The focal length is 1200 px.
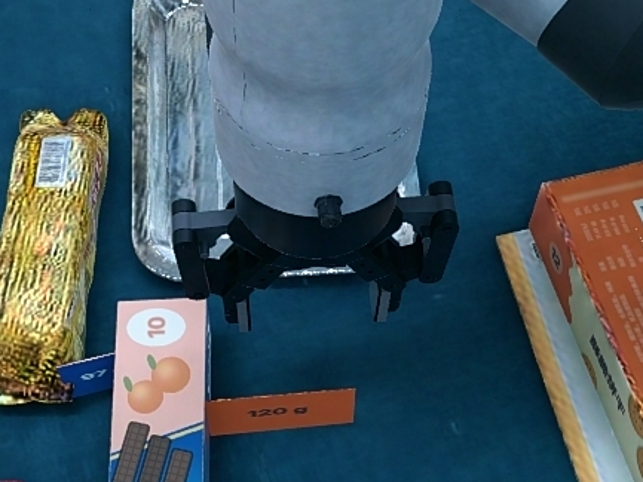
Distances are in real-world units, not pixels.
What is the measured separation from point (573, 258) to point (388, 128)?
0.952 ft

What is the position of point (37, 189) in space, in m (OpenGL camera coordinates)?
(-0.175, 0.032, -0.736)

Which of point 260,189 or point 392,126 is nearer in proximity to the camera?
point 392,126

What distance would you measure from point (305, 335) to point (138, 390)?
120mm

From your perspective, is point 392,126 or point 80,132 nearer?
point 392,126

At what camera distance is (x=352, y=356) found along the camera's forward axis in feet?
2.421

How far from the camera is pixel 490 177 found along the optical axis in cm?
80.6

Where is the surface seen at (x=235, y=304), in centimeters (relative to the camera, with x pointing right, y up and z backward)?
(-4.5, -3.4, -63.1)

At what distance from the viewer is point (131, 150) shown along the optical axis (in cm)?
81.1

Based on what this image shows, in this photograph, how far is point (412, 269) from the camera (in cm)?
61.6

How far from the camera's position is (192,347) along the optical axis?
2.249ft

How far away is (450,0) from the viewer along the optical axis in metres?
0.882

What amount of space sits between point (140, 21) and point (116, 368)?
0.932 feet

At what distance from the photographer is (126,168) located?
804mm

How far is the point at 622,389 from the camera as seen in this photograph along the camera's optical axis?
0.682 metres

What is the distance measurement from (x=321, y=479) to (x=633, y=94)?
1.155 ft

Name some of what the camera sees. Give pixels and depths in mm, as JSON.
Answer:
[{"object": "white book", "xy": [566, 381], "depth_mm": 729}, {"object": "orange snack box", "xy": [625, 260], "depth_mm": 712}, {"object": "golden snack package", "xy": [48, 249], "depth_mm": 716}]

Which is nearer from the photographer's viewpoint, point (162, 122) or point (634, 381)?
point (634, 381)
